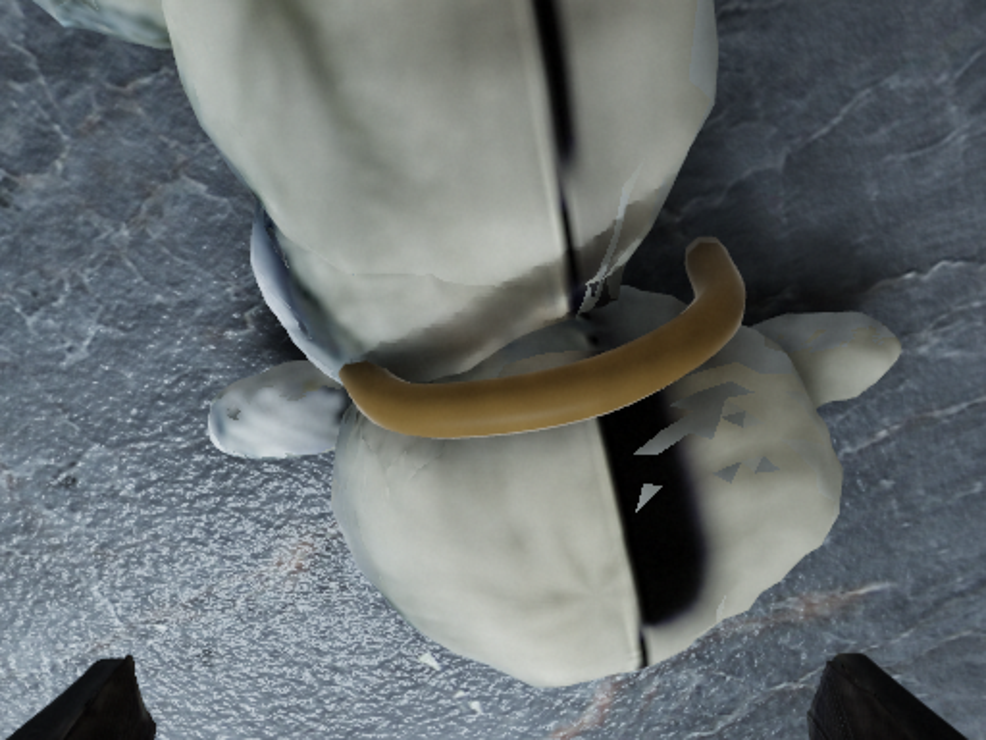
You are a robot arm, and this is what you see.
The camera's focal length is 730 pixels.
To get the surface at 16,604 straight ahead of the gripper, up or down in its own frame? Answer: down
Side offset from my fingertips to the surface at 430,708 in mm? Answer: left by 18mm
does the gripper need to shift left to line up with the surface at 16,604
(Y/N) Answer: Y
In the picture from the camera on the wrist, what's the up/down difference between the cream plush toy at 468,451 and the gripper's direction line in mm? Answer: up by 3mm
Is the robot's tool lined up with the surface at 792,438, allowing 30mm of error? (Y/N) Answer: N
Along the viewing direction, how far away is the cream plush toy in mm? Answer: 140mm
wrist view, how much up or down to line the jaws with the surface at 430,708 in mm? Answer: down by 136mm
